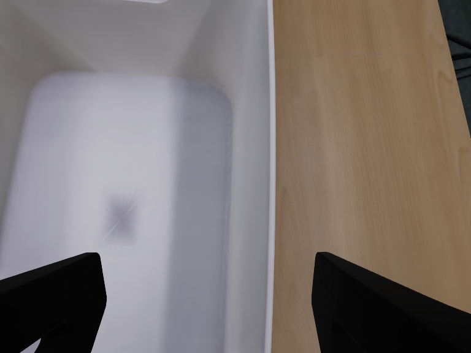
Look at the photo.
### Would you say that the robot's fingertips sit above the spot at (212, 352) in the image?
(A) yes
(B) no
(A)

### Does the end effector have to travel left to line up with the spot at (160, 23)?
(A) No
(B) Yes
(B)

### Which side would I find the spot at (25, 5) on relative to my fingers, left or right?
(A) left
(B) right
(A)

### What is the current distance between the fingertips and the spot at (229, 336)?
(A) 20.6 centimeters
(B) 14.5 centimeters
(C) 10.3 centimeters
(B)

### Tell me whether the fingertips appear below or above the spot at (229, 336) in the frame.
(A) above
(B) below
(A)

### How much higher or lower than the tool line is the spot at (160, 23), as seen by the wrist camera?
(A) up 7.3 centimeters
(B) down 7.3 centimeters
(A)

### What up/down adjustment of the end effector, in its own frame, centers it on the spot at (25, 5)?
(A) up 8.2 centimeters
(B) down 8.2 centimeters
(A)

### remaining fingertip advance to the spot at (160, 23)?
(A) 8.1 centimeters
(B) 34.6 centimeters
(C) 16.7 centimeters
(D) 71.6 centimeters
(C)

